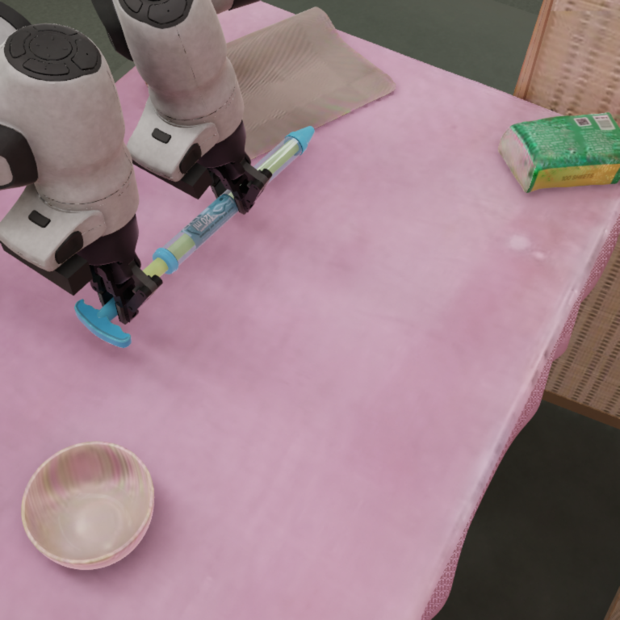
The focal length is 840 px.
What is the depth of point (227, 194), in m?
1.009
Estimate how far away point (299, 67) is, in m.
1.250
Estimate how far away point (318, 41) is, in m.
1.281
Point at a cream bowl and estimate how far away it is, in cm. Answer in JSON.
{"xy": [66, 514], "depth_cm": 81.7}
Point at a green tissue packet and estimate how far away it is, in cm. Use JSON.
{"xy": [535, 143], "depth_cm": 109.5}
